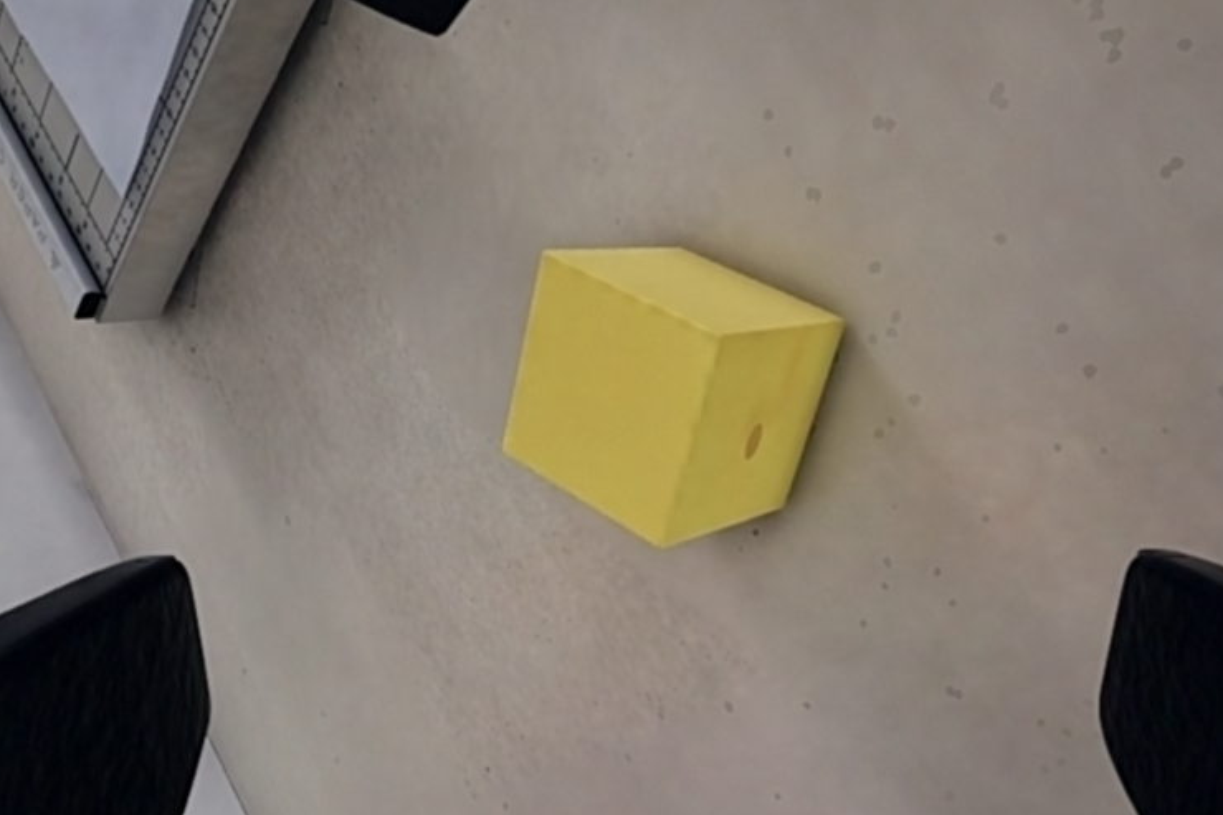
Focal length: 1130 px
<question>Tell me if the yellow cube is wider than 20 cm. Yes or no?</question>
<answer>no</answer>
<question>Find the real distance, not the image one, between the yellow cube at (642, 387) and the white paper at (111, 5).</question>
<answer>30.6 cm</answer>
